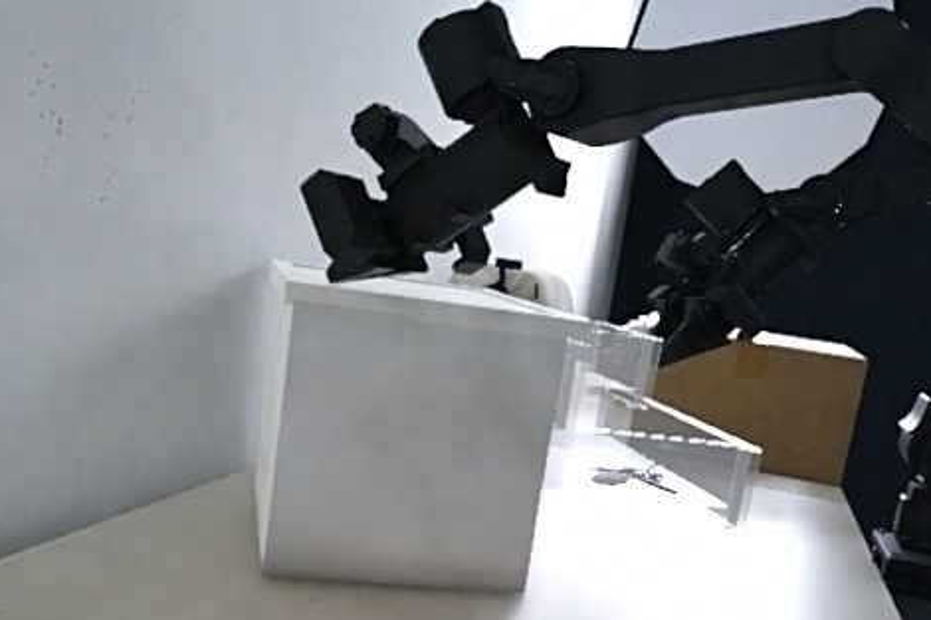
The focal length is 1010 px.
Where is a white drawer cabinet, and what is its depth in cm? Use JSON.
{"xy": [383, 466], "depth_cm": 81.3}
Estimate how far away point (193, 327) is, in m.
0.977
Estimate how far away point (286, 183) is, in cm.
110.6
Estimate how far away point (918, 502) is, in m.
1.077
